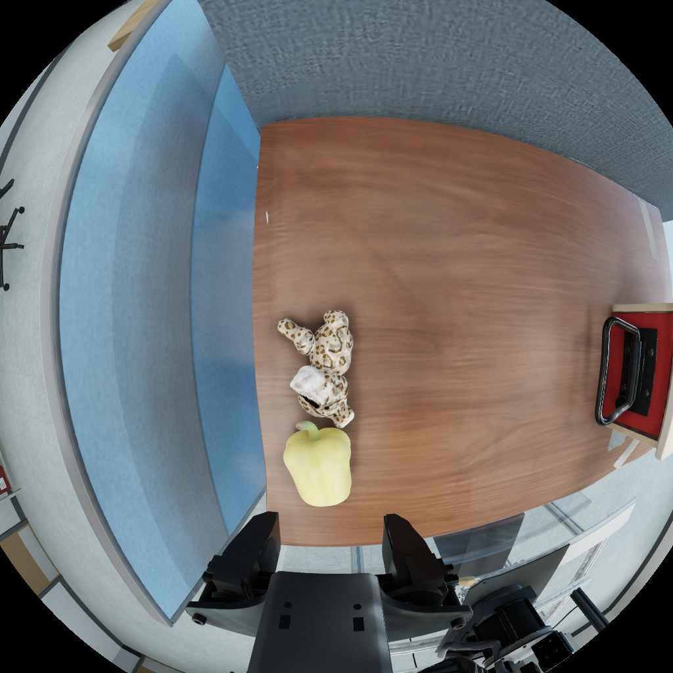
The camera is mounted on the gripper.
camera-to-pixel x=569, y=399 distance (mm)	197
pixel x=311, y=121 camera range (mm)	185
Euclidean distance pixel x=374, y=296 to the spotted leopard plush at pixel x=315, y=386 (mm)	78
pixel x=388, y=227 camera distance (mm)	191
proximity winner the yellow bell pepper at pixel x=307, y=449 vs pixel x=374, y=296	yellow bell pepper at pixel x=307, y=449
